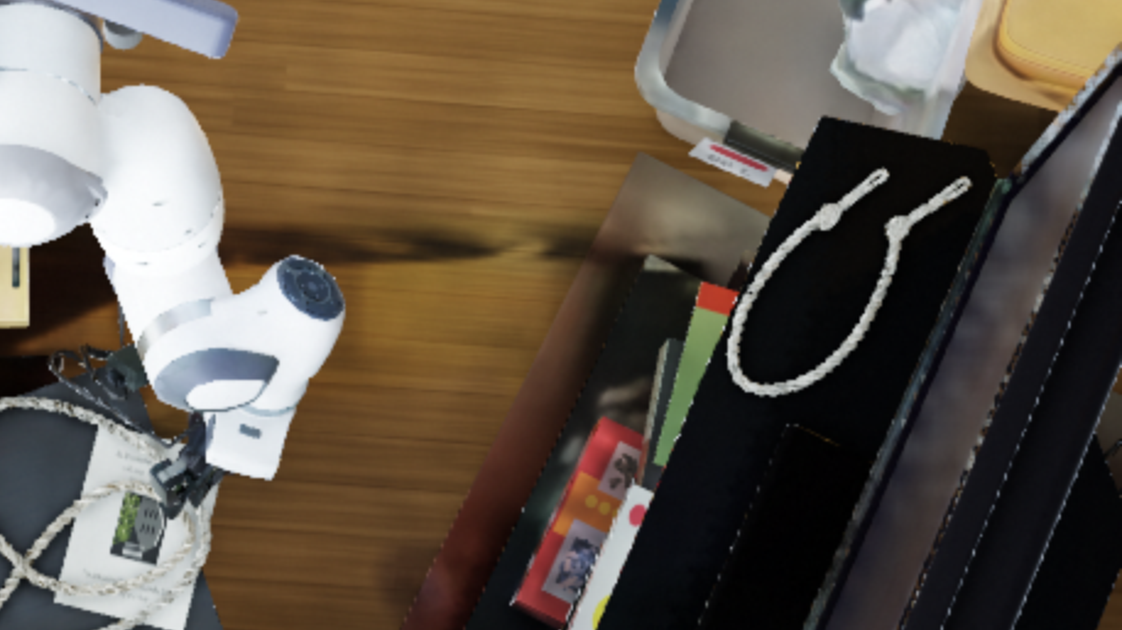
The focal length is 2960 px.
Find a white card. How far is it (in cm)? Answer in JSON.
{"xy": [118, 550], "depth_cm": 287.1}
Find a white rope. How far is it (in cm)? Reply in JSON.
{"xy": [3, 594], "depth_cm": 284.9}
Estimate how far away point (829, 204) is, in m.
2.90
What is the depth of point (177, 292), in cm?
257.1
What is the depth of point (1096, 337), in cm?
220.6
